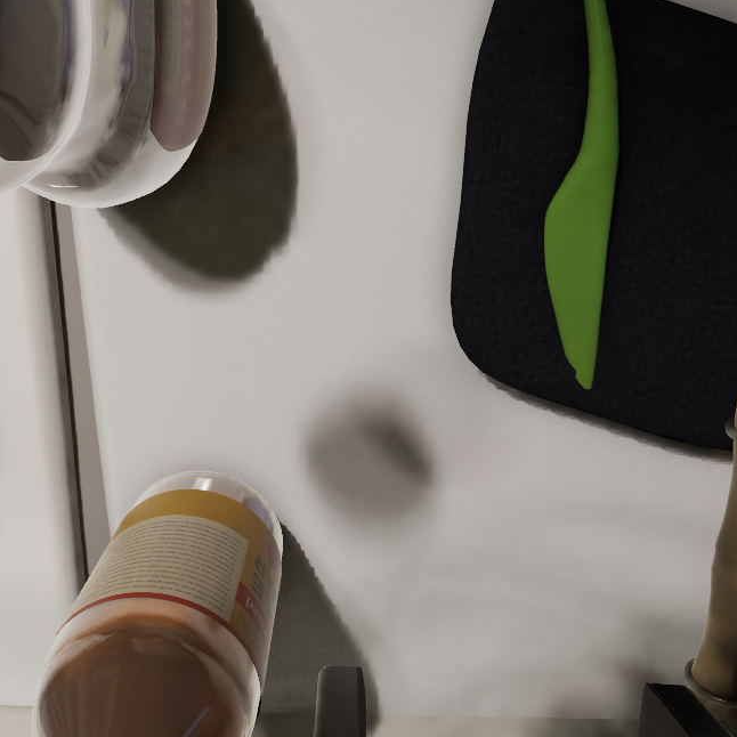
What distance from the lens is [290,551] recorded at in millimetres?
384

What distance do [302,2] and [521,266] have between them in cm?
11.3

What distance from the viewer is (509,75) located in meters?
0.324

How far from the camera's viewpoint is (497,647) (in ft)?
1.304

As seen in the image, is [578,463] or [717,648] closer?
[717,648]

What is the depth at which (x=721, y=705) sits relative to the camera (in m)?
0.266

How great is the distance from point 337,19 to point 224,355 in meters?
0.123

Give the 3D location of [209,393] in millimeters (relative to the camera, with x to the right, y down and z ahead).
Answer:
(-61, 10, 364)

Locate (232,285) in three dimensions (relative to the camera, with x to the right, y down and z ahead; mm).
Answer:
(-50, -30, 352)

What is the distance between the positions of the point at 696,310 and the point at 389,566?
0.503 ft

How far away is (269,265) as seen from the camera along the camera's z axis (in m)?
0.349

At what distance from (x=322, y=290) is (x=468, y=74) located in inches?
3.48

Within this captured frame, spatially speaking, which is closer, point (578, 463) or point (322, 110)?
point (322, 110)

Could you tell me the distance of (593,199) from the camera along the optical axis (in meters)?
0.324

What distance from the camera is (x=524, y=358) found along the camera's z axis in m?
0.339

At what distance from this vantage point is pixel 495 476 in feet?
1.227

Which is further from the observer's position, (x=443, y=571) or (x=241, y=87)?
(x=443, y=571)
